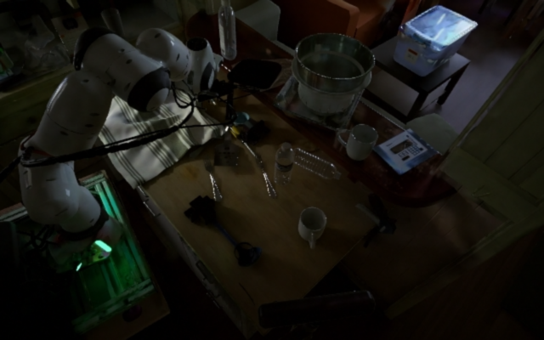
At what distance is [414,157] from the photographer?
1092 mm

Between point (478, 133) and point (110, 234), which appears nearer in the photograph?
point (478, 133)

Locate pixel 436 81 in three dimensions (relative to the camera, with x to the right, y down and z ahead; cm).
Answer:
(119.4, -64.5, 236.9)

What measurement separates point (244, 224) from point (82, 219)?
1.549 ft

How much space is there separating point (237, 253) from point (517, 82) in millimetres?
864

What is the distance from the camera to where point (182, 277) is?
1.89 metres

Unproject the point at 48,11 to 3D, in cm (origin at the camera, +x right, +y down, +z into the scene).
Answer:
(-118.1, -83.9, 172.7)

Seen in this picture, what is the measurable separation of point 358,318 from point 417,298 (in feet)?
1.44

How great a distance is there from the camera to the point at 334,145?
1.11m

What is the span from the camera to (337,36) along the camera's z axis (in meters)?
1.12

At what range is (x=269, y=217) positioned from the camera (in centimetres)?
111.6

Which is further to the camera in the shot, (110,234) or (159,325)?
(159,325)

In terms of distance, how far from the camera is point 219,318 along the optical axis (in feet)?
5.81

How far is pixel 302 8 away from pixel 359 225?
2293 mm

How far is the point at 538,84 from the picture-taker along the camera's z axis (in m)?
0.72

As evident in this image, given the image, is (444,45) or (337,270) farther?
(444,45)

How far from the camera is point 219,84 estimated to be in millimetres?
1218
